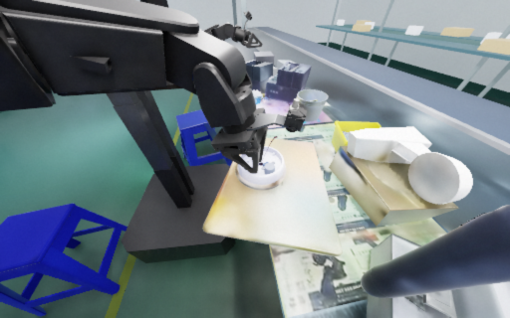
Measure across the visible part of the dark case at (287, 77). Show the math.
True size ≈ 20.7 cm
Edge pixels: (281, 101), (292, 62)
Size in pixels = √((292 − 281)² + (101 − 62)²) = 41 px
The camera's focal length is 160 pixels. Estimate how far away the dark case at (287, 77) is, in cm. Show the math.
Depth = focal length × true size ÷ size in pixels = 160 × 20.7 ÷ 41 = 80.8 cm
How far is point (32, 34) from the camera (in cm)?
11.9
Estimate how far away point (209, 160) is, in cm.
147.9
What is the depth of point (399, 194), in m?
0.33
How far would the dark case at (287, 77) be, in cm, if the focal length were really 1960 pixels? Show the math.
Depth = focal length × true size ÷ size in pixels = 1960 × 20.7 ÷ 41 = 989.6 cm
